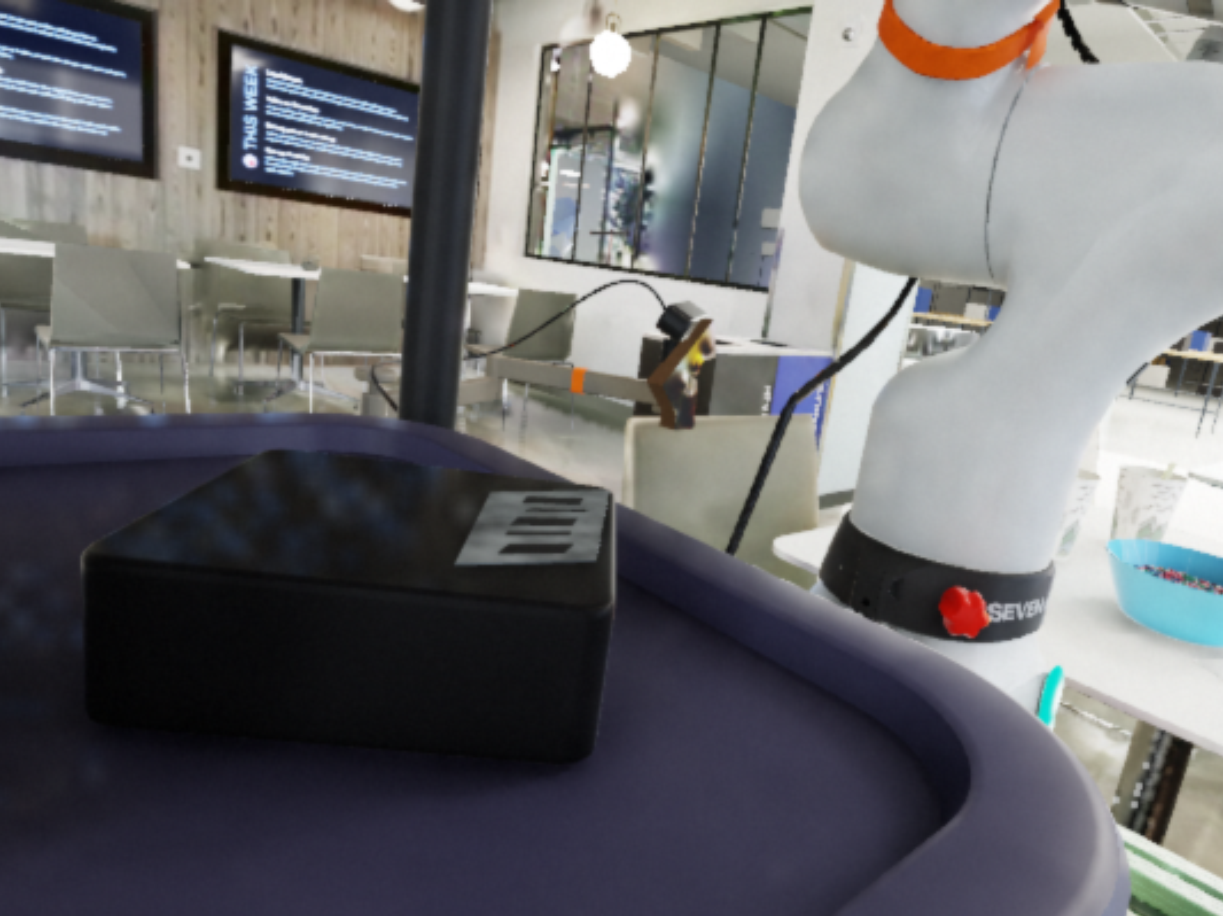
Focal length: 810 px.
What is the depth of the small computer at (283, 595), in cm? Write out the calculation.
Real span ≈ 10.6 cm
Edges: (80, 578), (612, 623)
Apparent span = √((612 - 80)² + (623 - 578)²) = 534 px
Distance = focal length × real span / apparent span = 810 × 10.6 / 534 = 16.1 cm
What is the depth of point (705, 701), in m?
0.217
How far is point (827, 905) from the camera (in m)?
0.151
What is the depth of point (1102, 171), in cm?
34.7
